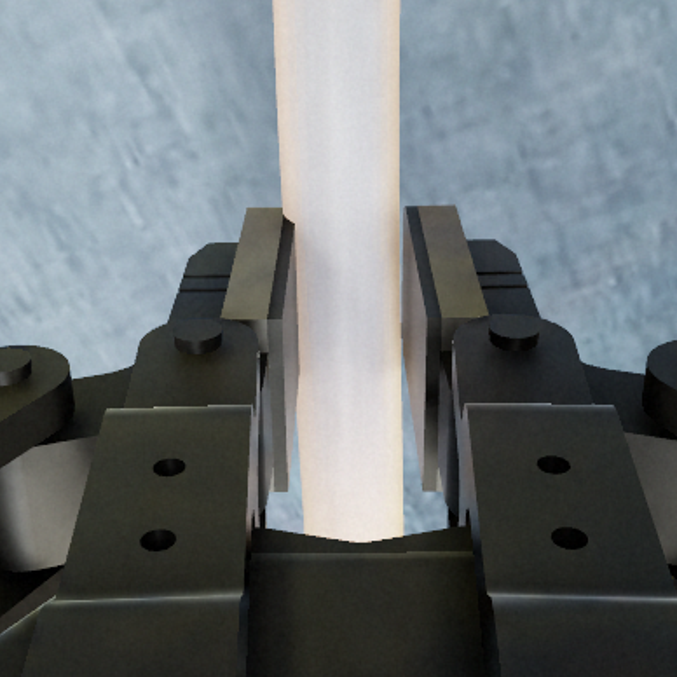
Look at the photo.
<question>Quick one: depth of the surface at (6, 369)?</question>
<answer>11.0 cm</answer>
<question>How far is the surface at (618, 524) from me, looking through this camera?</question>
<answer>8.2 cm</answer>
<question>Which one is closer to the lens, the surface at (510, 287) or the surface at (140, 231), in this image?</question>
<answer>The surface at (510, 287)</answer>
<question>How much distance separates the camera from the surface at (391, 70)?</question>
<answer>14.1 cm</answer>
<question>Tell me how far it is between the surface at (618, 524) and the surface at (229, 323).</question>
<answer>5.2 cm</answer>
